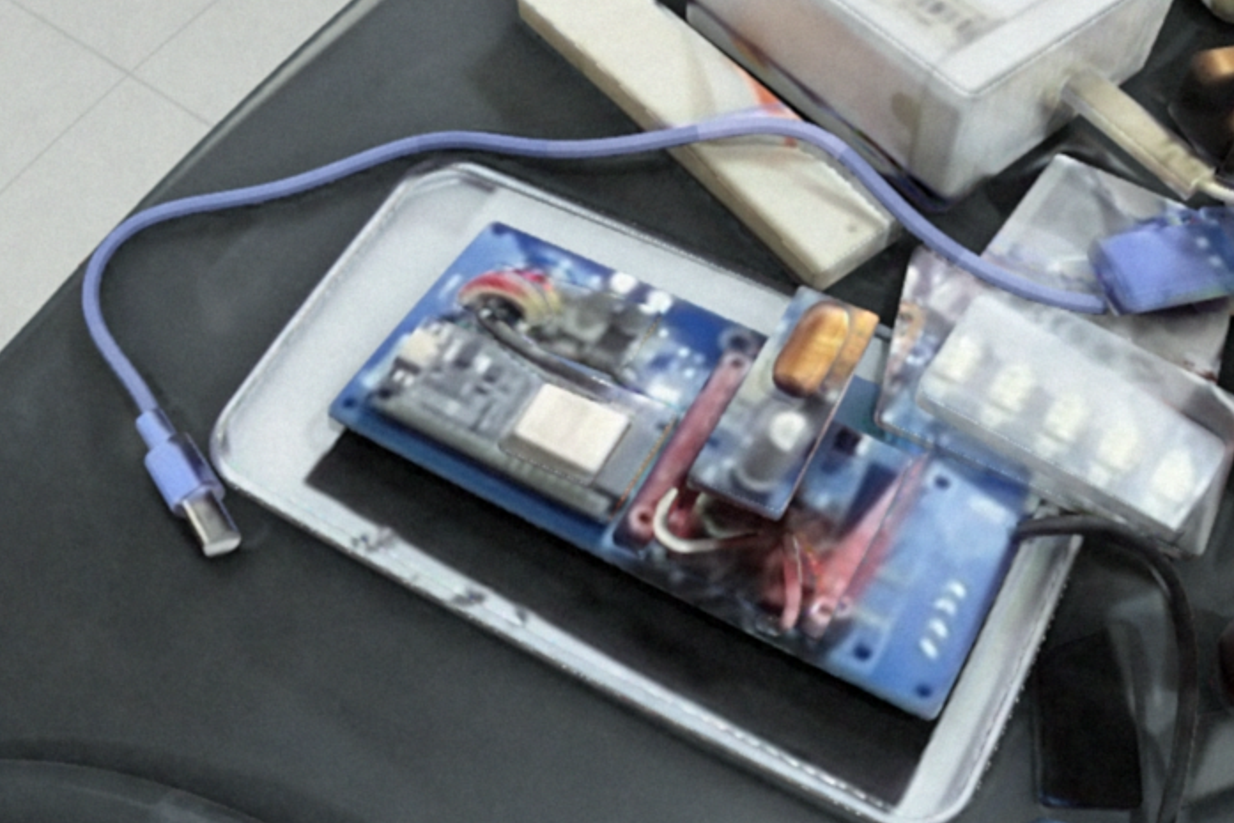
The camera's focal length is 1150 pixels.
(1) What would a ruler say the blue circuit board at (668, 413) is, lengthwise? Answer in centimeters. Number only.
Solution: 13.3
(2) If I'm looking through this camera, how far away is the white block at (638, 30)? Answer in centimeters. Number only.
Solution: 27.3
